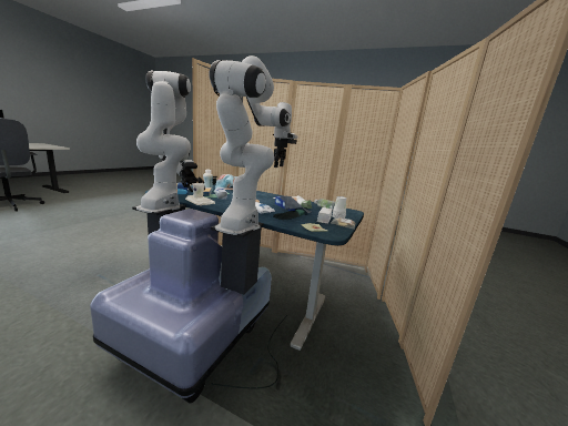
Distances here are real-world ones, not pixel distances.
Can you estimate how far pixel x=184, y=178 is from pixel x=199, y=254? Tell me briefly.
Approximately 0.628 m.

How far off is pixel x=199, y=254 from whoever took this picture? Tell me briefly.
1.135 m or so.

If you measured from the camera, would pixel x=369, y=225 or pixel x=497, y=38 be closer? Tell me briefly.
Pixel x=497, y=38, by the look of it.

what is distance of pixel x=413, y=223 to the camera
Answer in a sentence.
The camera is 1.639 m from pixel x=413, y=223.

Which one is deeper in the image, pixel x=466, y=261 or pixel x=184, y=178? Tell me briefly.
pixel x=184, y=178

